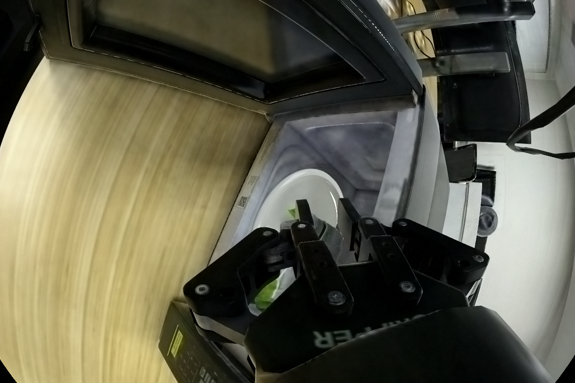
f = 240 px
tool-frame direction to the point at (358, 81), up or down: up
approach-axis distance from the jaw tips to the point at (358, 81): 77 mm
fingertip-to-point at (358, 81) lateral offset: 48 mm right
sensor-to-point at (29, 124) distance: 149 mm
